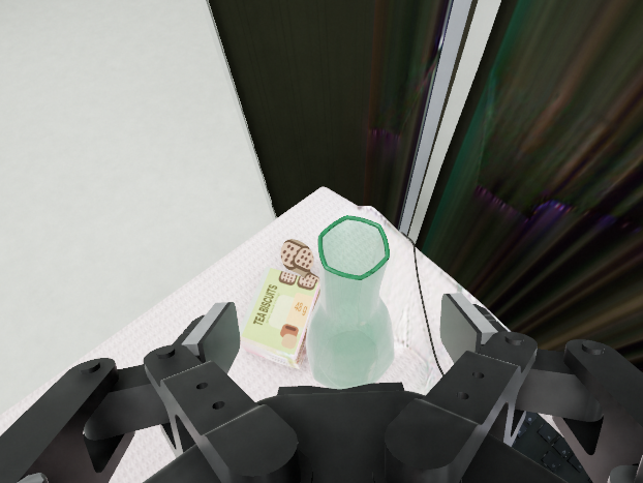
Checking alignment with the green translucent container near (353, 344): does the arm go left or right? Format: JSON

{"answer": "right"}

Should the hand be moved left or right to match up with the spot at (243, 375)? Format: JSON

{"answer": "left"}

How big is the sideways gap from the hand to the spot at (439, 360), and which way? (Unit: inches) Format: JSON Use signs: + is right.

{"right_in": 5.0}

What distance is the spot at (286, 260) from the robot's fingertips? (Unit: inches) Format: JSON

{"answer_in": 12.1}

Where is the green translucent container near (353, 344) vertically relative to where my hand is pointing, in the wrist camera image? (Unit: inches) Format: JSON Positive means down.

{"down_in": 3.1}

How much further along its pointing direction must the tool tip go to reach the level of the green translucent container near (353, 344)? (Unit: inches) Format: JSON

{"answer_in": 4.4}

